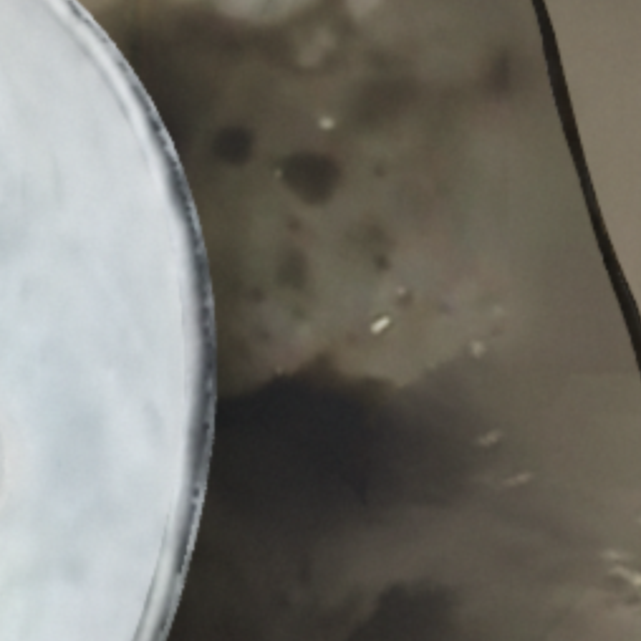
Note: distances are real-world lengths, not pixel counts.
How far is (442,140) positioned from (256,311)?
0.073 meters

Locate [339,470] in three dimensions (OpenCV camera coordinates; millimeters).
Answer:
(5, 40, 274)

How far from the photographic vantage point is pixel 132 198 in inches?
7.87

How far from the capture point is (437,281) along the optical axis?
292mm

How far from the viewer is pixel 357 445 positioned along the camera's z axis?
0.276 m

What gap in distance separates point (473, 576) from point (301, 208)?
114mm

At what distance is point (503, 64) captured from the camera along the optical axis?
0.314m

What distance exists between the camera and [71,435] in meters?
0.255

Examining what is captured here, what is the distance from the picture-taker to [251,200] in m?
0.303

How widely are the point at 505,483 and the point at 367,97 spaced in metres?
0.120

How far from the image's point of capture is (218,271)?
296 millimetres

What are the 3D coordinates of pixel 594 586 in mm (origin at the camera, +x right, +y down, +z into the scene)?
(68, 67, 260)

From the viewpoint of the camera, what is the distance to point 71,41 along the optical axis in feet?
0.593

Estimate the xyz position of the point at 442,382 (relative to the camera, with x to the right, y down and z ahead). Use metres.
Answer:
(0.032, 0.017, 0.281)

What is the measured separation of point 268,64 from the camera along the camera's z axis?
1.047ft

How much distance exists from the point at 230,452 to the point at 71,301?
0.200ft

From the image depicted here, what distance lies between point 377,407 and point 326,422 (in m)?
0.014
